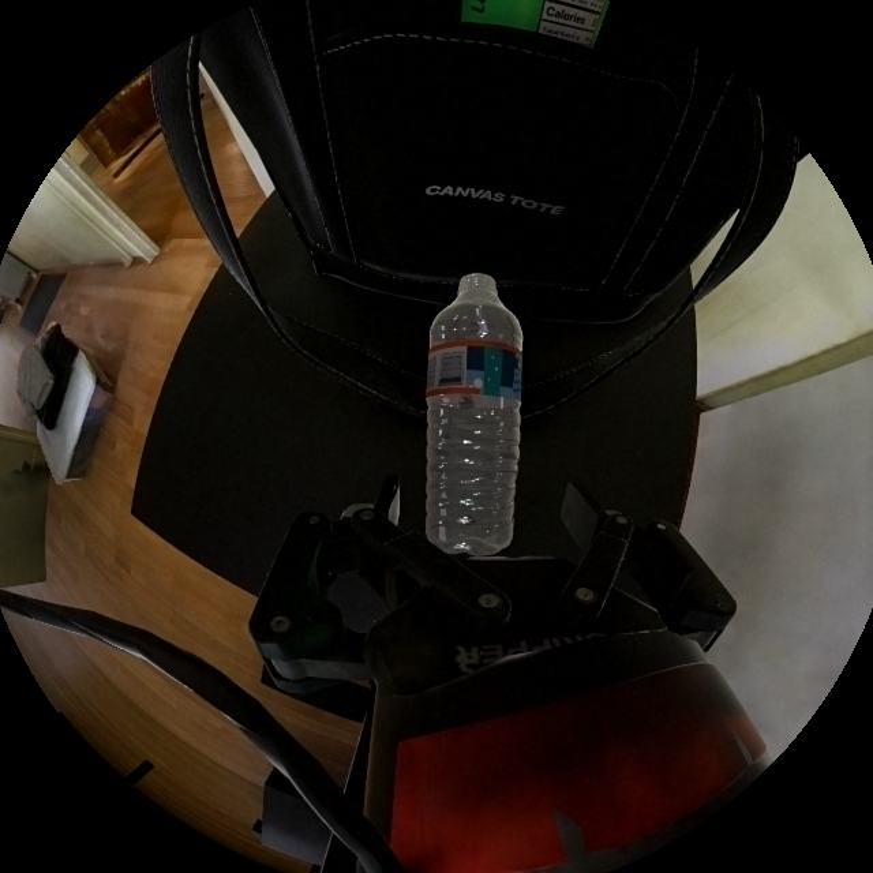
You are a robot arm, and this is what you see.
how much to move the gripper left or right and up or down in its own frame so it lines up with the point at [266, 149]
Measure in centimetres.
Aligning the claw with the point at [266, 149] in the gripper's own frame takes 16.3 cm to the left and 25.2 cm up.
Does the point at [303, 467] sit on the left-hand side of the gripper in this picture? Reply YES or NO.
YES.
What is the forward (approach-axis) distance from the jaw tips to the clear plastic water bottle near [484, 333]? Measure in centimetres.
The clear plastic water bottle near [484, 333] is 4.2 cm ahead.
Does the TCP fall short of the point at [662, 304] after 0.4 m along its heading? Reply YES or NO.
NO.
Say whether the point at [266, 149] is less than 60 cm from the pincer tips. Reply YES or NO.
YES.
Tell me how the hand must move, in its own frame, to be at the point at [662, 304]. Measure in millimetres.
Measured from the fingertips in the end effector's frame, the point at [662, 304] lies 228 mm to the right, 134 mm up and 154 mm forward.
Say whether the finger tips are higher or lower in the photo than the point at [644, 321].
In the photo, the finger tips appear lower than the point at [644, 321].
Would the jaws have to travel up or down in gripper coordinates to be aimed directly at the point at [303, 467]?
In the tool frame, pointing straight at the point at [303, 467] requires the gripper to move down.
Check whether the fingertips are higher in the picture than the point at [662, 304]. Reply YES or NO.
NO.
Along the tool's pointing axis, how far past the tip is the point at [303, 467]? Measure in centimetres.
7.4 cm from the fingertips.
